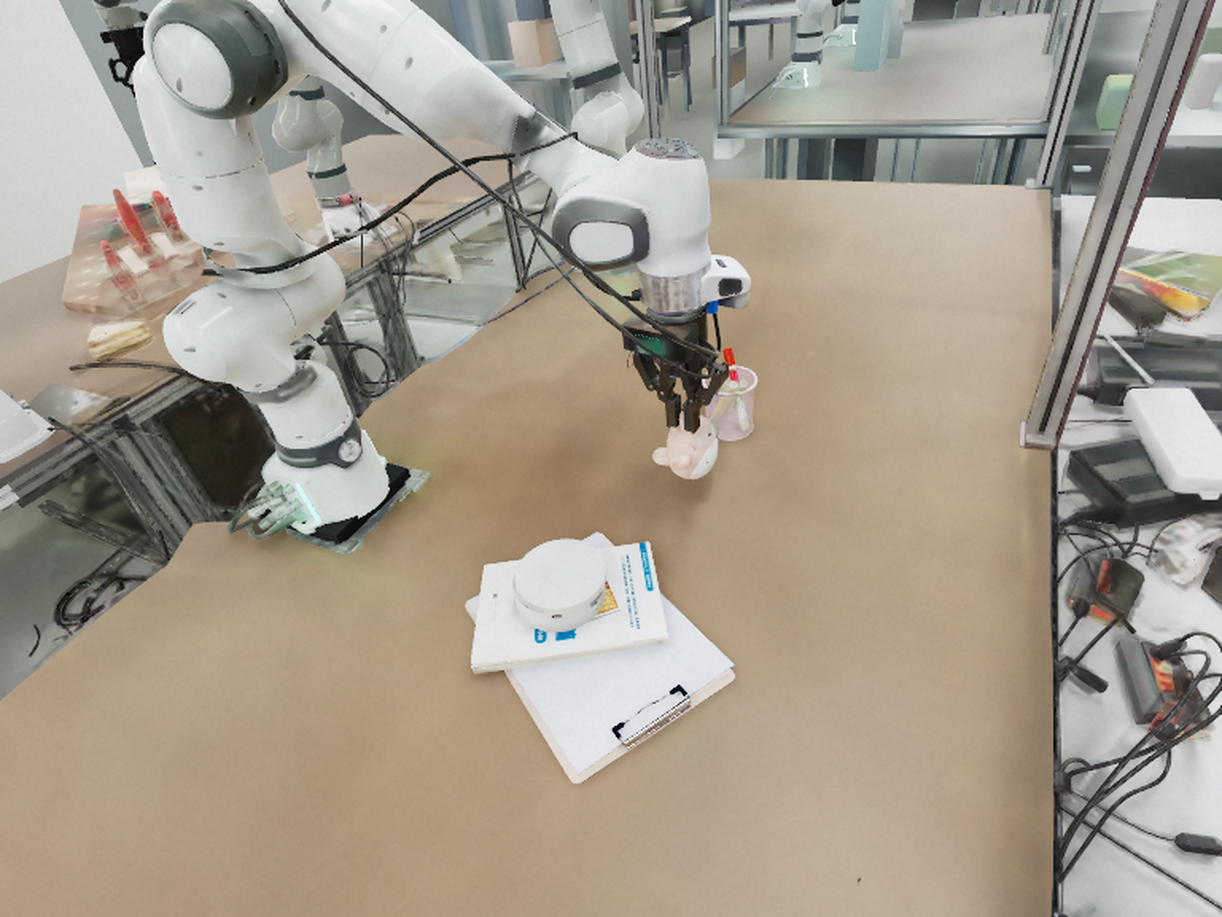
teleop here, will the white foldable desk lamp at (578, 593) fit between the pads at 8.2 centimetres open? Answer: No.
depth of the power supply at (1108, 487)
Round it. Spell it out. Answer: Ninety-three centimetres.
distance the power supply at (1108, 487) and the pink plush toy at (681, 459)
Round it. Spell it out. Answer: Fifty-eight centimetres.
